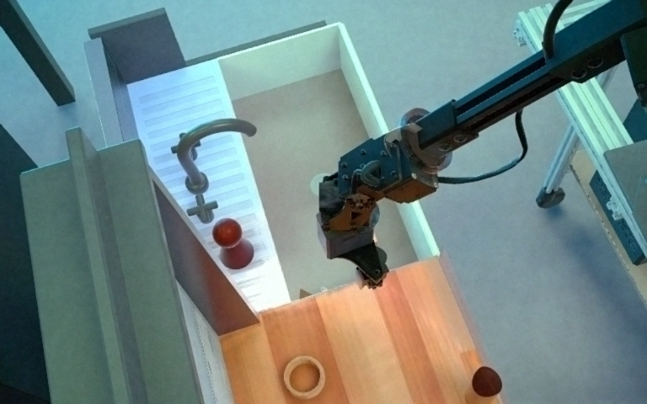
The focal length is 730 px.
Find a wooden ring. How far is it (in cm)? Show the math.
Location: (298, 359)
Endpoints: (304, 356), (304, 398)
Size in the image = 398 - 356 = 42 px
True size ≈ 4.1 cm
Depth = focal length × true size / size in the image = 730 × 4.1 / 42 = 71.3 cm
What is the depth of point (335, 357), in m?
0.737
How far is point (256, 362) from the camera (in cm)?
74.1
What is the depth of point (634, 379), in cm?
123.0
